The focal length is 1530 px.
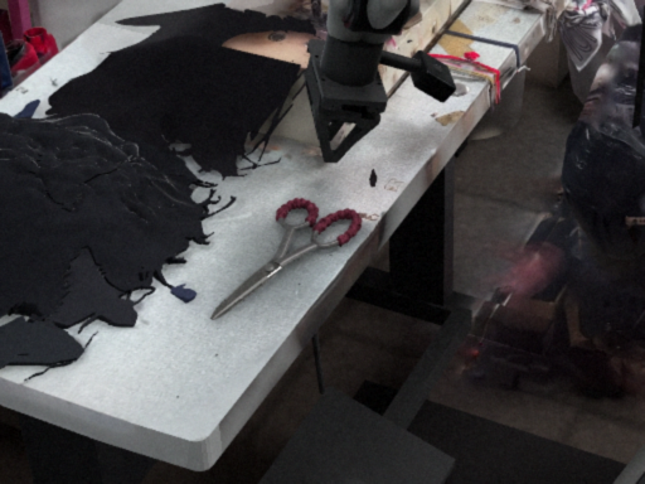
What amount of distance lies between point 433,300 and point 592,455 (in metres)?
0.397

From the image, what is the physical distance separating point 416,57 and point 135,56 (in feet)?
1.218

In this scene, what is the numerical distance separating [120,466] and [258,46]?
1.597 feet

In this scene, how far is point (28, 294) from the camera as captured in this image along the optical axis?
1517mm

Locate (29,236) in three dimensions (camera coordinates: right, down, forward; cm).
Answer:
(-29.1, -0.6, 151.8)

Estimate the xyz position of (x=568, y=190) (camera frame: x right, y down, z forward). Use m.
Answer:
(0.380, -0.079, 2.362)

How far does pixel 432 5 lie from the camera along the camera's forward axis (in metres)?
1.834

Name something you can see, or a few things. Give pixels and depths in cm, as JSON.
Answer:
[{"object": "grey scissors", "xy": [270, 269], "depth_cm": 154.2}]

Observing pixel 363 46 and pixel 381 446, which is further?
pixel 381 446

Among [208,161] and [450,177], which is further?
[450,177]

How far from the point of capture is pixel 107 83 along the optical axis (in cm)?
175.7

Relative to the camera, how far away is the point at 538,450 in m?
2.358

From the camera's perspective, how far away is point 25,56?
6.359 feet

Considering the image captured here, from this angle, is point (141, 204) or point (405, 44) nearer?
point (141, 204)

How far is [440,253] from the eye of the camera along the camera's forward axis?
250.9 centimetres

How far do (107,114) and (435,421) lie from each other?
90.5 centimetres

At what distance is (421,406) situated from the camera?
2.407m

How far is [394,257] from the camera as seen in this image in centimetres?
256.3
